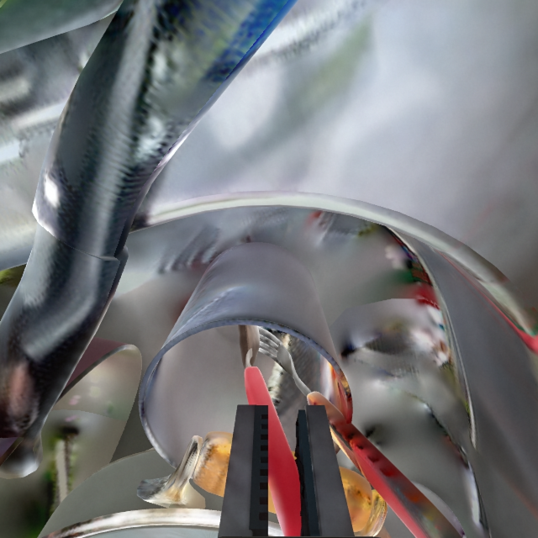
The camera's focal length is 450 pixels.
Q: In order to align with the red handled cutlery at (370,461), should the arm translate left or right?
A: Pretty sure it's right.
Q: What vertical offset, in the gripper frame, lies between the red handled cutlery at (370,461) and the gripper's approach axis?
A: You need 3.0 cm down.
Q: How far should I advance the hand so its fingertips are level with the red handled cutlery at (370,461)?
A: Roughly 2.1 cm.
